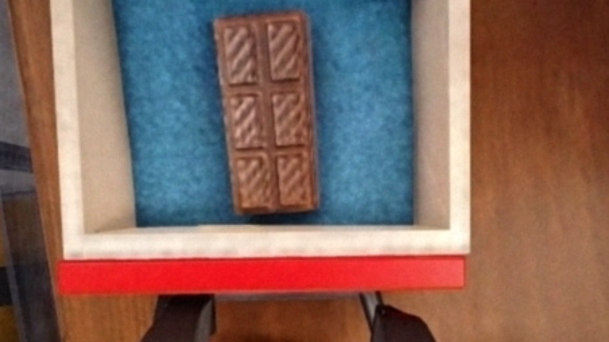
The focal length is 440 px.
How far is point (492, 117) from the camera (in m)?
0.203
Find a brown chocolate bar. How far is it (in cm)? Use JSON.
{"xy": [262, 174], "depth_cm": 14.4}
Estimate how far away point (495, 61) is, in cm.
20.1
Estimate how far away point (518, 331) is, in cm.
20.9
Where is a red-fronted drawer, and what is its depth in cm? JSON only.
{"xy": [88, 124], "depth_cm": 12.2}
